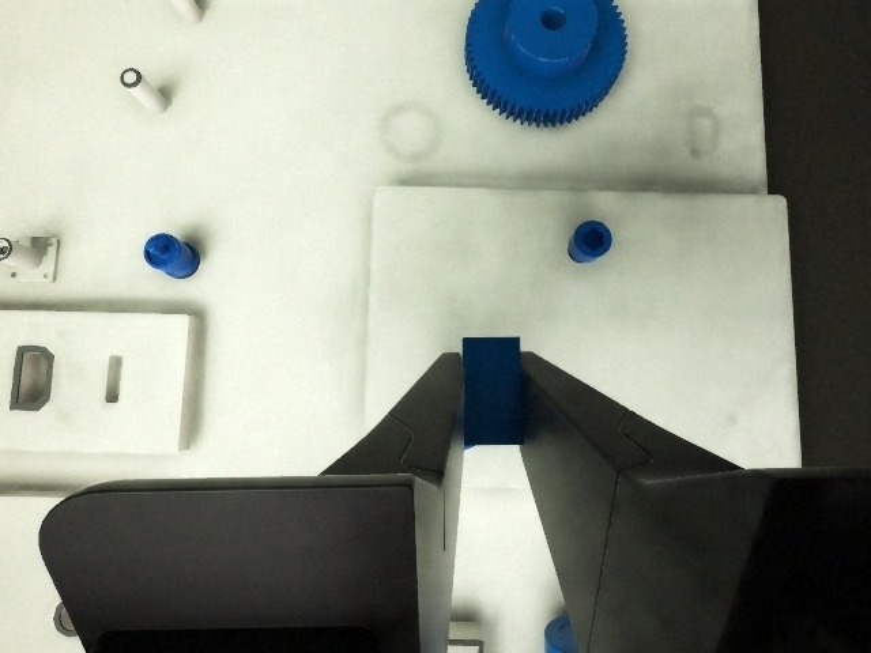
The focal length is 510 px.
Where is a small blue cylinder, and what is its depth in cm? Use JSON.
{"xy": [581, 246], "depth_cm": 16.7}
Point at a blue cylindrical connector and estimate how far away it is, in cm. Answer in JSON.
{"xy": [163, 250], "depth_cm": 17.9}
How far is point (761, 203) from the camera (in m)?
0.18
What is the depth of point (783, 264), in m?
0.18
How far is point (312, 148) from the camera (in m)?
0.20
